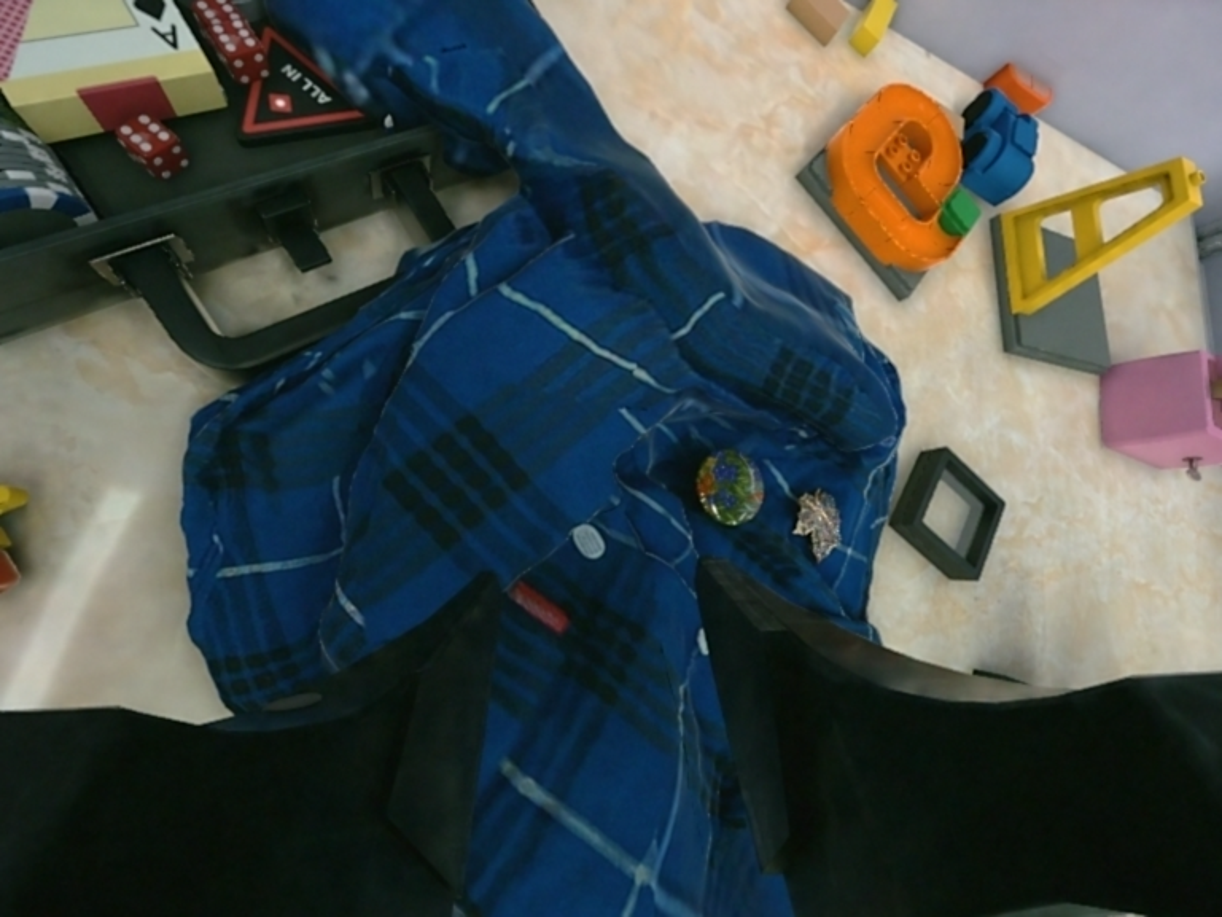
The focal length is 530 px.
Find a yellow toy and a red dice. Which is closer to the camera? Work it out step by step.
Yellow toy: at (1031, 269), depth ≈ 44.3 cm
Red dice: at (229, 48), depth ≈ 21.8 cm
Depths: 21.8 < 44.3
Closer: red dice
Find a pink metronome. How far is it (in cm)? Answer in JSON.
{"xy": [1140, 424], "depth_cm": 46.3}
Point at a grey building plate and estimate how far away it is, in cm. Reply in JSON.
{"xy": [1033, 335], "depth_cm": 45.0}
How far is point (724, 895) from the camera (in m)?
0.229
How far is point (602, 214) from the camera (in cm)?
22.1
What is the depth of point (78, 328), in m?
0.231
